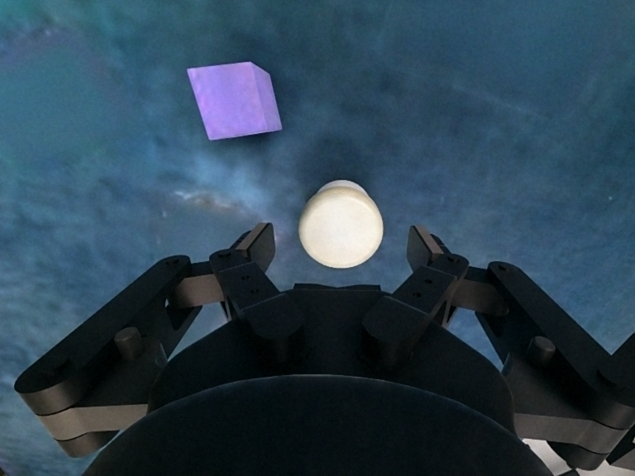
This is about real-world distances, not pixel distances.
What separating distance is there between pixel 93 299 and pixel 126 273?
0.175 ft

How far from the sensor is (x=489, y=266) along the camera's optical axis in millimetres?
93

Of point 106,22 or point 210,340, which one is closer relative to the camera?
point 210,340

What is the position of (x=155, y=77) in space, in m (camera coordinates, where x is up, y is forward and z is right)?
(0.108, 0.183, -0.105)

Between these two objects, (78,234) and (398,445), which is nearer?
(398,445)

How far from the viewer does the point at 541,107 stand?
0.156 meters

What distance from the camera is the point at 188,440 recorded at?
2.6 centimetres

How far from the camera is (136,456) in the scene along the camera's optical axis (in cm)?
2.7

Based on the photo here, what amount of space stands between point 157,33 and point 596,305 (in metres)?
0.420

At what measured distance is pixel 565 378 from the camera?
54mm

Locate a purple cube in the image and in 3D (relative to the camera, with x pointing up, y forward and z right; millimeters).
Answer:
[250, 99], at (79, 149, -35)

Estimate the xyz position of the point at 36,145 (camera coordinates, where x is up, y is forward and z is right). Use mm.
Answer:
(70, 215, -205)

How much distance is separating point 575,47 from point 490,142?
0.069 m

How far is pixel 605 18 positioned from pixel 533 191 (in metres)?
0.107

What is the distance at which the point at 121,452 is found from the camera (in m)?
0.029

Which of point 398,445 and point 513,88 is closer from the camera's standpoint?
point 398,445

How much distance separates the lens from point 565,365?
0.054 meters

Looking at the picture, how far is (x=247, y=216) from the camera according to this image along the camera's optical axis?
21.8cm
